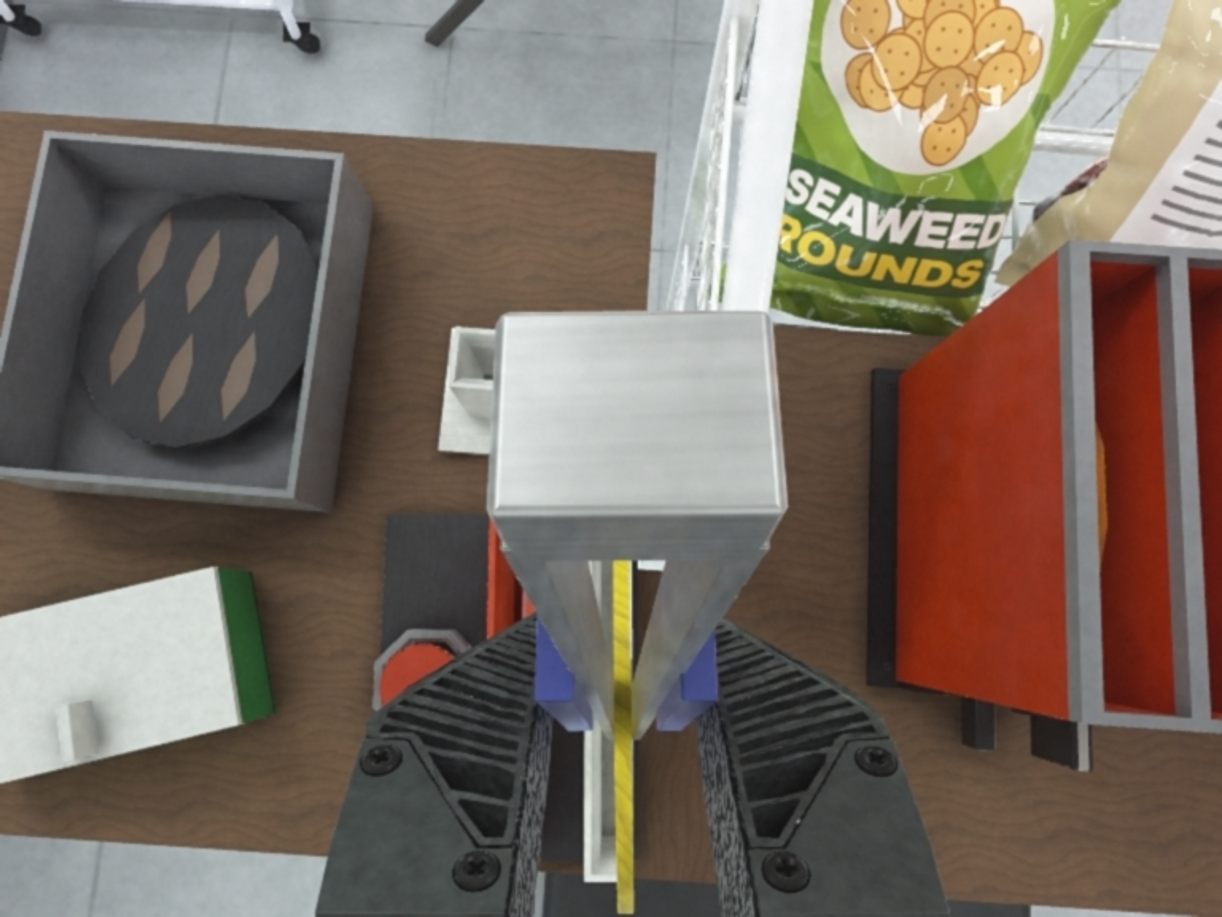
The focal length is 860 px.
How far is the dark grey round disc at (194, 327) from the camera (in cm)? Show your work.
Real span ≈ 14.7 cm
Edge pixels: (177, 448), (214, 196)
Apparent span = √((214 - 177)² + (448 - 196)²) = 255 px
Depth = focal length · real span / apparent span = 860 · 14.7 / 255 = 49.6 cm
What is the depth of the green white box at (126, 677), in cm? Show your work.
Real span ≈ 7.6 cm
Edge pixels: (106, 592), (143, 747)
Apparent span = √((143 - 106)² + (747 - 592)²) = 159 px
Depth = focal length · real span / apparent span = 860 · 7.6 / 159 = 41.1 cm
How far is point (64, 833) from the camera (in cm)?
44.2
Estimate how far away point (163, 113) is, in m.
1.495
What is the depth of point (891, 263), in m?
0.449
